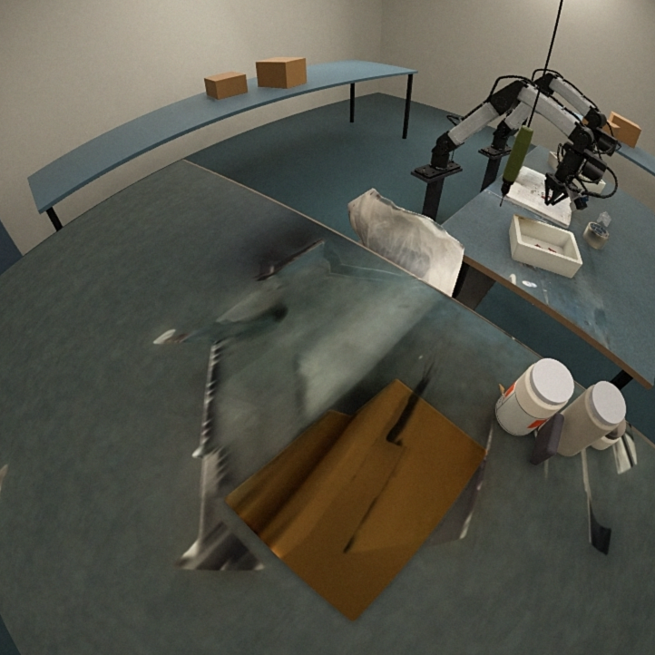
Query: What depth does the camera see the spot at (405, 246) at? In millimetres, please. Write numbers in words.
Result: Eight hundred forty millimetres
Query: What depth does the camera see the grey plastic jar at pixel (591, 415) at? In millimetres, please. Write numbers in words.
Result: Four hundred fifteen millimetres
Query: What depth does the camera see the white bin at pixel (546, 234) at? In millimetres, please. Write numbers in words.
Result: Eight hundred sixty-three millimetres
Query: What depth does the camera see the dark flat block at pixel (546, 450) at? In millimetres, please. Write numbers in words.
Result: Four hundred fifty-two millimetres
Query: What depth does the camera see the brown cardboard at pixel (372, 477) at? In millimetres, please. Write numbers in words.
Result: Five hundred millimetres
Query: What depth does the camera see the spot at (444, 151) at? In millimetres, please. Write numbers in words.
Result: One thousand eight millimetres
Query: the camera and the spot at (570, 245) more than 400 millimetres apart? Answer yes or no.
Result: Yes
